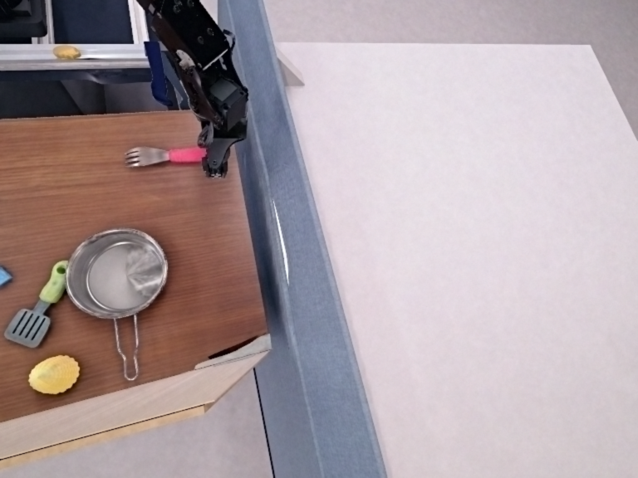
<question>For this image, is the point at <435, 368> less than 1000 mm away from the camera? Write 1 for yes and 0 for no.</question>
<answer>1</answer>
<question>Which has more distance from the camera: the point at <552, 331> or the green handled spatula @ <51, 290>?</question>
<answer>The point at <552, 331>.</answer>
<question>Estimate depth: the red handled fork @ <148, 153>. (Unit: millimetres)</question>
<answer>418 mm.</answer>
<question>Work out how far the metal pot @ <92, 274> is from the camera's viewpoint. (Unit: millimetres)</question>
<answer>374 mm.</answer>
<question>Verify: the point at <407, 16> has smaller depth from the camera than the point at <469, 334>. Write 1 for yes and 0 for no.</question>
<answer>0</answer>
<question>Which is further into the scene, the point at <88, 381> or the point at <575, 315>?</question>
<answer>The point at <575, 315>.</answer>
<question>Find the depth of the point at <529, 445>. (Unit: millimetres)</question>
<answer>430 mm.</answer>
